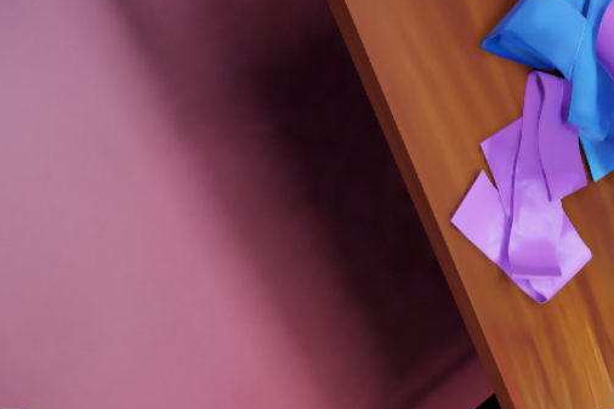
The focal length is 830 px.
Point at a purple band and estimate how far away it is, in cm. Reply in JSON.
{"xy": [538, 212], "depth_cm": 69.5}
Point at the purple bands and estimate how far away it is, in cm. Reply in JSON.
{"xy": [489, 234], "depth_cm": 69.1}
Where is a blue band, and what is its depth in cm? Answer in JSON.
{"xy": [543, 46], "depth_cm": 65.0}
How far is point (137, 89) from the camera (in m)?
1.260
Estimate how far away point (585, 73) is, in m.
0.678
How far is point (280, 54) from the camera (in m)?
1.355
